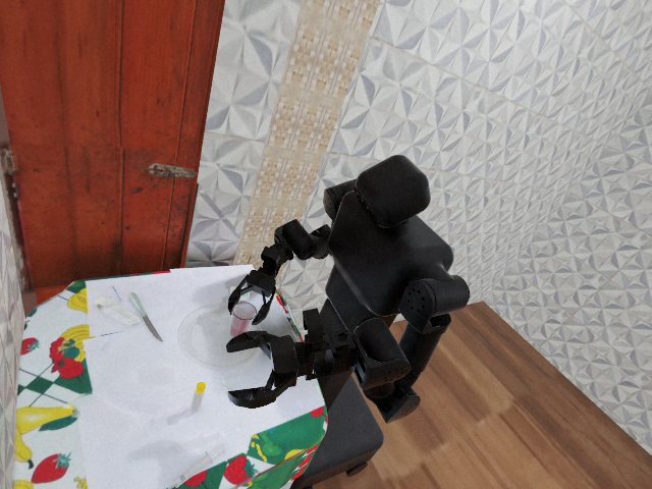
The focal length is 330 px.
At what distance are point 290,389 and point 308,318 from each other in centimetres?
43.2

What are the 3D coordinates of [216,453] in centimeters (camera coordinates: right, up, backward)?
(-23.6, -45.2, -72.0)

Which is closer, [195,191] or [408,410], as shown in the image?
[408,410]

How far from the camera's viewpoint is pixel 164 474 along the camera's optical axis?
668 mm

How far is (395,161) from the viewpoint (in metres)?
0.804

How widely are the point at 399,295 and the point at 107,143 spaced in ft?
2.781

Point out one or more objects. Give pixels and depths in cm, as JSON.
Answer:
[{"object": "white packet", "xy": [110, 311], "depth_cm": 90.8}, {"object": "clear cup", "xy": [238, 325], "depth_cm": 93.0}, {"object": "white sheet", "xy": [126, 379], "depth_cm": 79.0}, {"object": "knife", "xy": [131, 295], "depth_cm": 97.1}]

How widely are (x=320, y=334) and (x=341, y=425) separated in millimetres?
1008

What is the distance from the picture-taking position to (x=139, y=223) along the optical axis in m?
1.044

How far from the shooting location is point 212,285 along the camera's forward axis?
1130mm

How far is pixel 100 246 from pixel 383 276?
0.866 meters

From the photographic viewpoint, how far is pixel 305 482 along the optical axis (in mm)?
1244

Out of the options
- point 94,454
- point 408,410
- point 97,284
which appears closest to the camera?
point 94,454

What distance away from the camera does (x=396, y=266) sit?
78.1cm

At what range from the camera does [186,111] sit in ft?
2.994

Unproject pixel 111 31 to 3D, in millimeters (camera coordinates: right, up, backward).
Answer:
(-474, 472, -737)

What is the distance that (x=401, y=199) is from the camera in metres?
0.759

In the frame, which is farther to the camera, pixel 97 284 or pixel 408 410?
pixel 97 284
